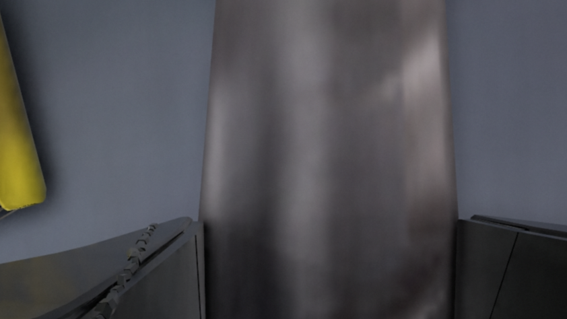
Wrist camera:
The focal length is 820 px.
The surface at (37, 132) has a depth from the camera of 0.163 meters.
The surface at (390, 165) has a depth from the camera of 0.081 meters.
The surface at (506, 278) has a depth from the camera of 0.074 meters.
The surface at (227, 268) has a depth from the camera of 0.084 meters.
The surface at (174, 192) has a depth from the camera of 0.152 meters.
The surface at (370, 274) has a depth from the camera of 0.080 meters.
